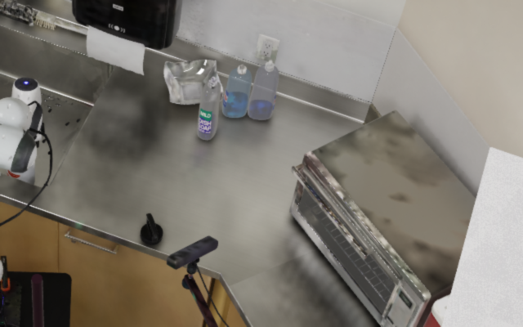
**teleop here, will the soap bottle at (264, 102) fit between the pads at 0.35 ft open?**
Yes.

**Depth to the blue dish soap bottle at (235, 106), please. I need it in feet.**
Roughly 12.9 ft.

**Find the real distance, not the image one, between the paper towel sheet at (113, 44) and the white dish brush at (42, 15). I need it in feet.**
Roughly 1.2 ft.

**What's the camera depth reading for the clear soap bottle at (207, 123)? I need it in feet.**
Roughly 12.6 ft.

